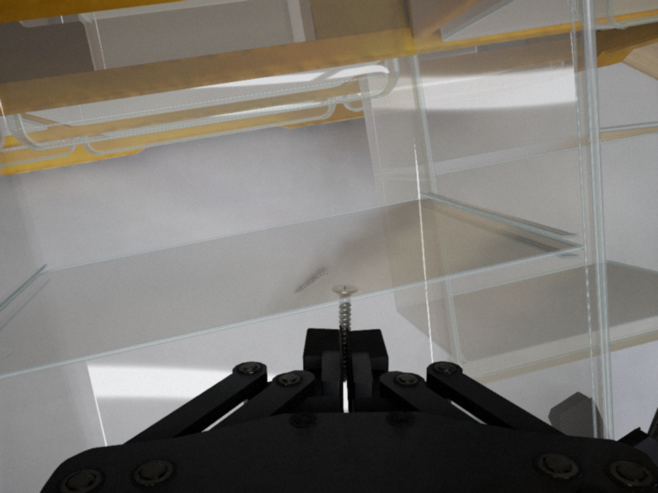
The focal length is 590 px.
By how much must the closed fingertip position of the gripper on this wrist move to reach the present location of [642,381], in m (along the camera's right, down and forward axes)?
(0.237, 0.077, 0.295)

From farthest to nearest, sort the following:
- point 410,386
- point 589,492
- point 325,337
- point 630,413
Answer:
point 630,413
point 325,337
point 410,386
point 589,492

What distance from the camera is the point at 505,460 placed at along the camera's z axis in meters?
0.09

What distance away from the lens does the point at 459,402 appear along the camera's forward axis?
4.56 inches

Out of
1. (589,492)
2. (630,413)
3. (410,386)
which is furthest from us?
(630,413)

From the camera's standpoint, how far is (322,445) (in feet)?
0.30

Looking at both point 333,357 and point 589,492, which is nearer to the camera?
point 589,492

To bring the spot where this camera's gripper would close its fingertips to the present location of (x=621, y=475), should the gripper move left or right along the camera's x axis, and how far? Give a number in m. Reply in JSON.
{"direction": "right", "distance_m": 0.038}

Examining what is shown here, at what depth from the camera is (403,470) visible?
0.09 metres

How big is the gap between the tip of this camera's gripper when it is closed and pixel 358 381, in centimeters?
3.7

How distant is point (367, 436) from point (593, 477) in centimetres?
3.3

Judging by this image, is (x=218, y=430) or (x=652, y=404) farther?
(x=652, y=404)

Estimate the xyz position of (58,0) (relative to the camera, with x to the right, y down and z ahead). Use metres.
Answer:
(-0.032, -0.029, 0.069)

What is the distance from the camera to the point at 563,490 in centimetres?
8.2

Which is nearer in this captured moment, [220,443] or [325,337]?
[220,443]

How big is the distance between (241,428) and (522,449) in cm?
4.5

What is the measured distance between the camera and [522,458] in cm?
8.9

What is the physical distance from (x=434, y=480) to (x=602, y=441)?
29 mm

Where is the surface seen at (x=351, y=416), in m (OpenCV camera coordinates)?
(0.004, 0.029, 0.101)

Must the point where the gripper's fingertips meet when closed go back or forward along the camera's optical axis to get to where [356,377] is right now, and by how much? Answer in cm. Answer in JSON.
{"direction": "back", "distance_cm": 3.5}

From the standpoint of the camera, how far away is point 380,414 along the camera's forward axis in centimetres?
10.2

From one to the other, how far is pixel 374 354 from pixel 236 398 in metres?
0.03

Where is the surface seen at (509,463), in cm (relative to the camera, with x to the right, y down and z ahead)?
(2.7, 3.2, 8.8)

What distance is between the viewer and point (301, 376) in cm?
12.2

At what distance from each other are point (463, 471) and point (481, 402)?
0.03m

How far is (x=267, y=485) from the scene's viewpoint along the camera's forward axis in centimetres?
8.4
